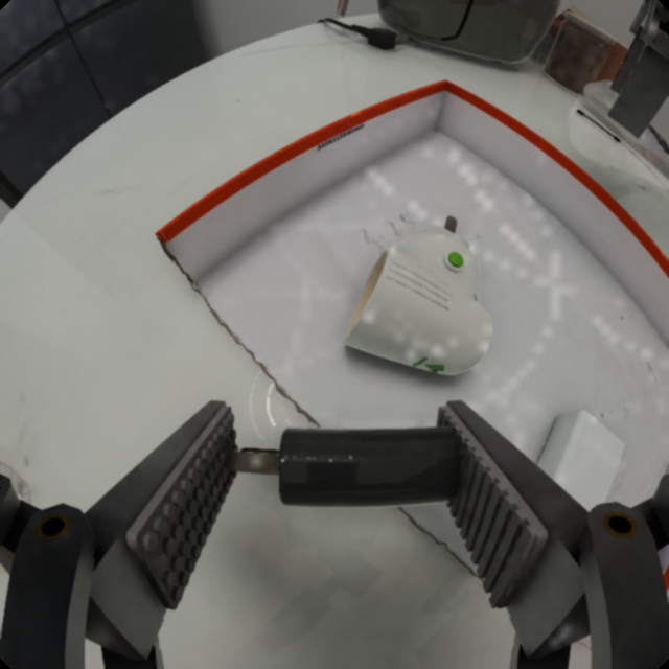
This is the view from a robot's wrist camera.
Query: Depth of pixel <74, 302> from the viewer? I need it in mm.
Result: ~162 millimeters
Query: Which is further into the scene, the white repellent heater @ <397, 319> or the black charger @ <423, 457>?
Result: the white repellent heater
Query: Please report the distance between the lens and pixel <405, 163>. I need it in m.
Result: ~0.196 meters
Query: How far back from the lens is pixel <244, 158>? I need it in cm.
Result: ~20.0 centimeters
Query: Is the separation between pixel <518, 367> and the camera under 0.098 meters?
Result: nope
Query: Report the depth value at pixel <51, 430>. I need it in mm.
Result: ~134 millimeters
